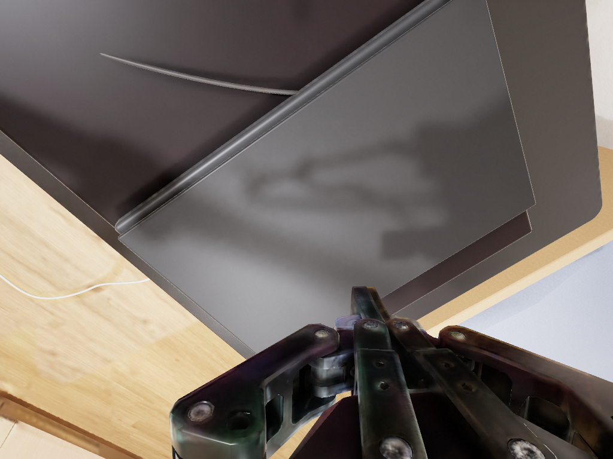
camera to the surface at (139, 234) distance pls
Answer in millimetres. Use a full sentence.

The camera sees the surface at (139, 234) at a depth of 277 millimeters.

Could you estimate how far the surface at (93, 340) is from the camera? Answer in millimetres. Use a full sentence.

From the viewpoint of this photo, the surface at (93, 340) is 1369 millimeters away.

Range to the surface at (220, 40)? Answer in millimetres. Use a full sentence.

The range from the camera to the surface at (220, 40) is 244 millimeters.

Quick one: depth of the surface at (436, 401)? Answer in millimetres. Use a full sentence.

The photo places the surface at (436, 401) at a depth of 86 millimeters.

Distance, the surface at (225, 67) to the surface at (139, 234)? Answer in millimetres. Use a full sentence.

In the real scene, the surface at (225, 67) and the surface at (139, 234) are separated by 152 millimeters, point to point.

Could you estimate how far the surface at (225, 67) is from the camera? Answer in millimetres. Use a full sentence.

From the viewpoint of this photo, the surface at (225, 67) is 252 millimeters away.

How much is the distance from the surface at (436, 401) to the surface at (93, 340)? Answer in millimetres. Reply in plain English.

Straight-line distance, the surface at (436, 401) to the surface at (93, 340): 1629 millimeters.

